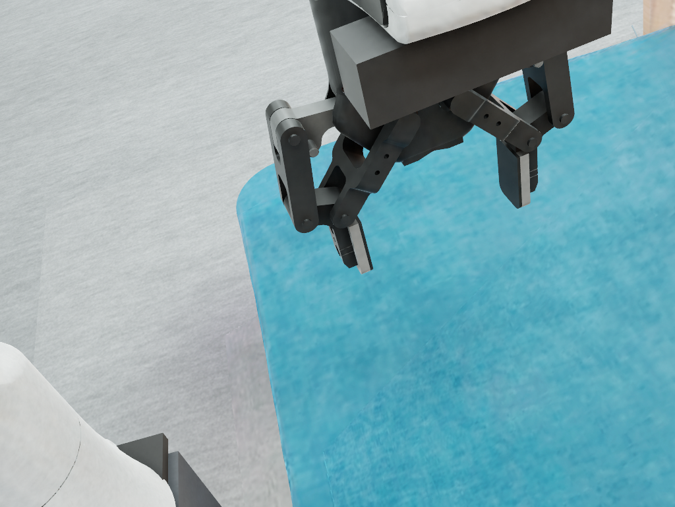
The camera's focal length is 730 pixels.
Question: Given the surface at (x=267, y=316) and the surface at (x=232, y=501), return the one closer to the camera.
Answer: surface at (x=267, y=316)

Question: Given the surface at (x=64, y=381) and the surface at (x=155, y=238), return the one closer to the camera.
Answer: surface at (x=64, y=381)

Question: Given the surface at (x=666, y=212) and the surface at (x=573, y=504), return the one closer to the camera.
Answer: surface at (x=573, y=504)

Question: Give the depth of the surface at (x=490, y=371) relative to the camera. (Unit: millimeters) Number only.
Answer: 658

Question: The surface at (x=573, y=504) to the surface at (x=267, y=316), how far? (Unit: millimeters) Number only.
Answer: 350

